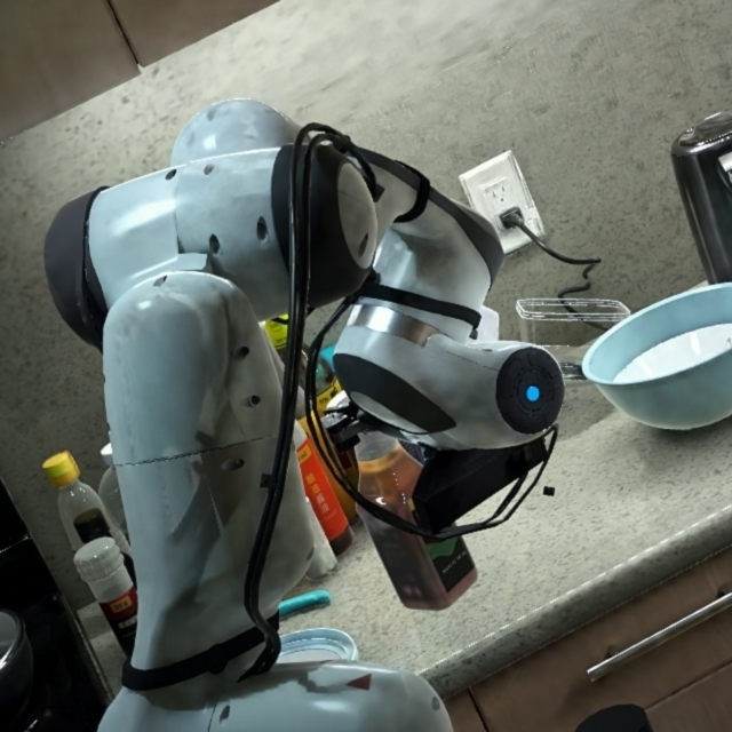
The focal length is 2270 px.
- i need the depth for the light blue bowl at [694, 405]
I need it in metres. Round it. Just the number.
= 2.3
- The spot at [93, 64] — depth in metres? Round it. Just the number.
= 2.3
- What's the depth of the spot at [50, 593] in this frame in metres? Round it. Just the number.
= 2.5
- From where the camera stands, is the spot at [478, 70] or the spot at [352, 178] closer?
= spot at [352, 178]
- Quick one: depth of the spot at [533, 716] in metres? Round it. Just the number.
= 2.2
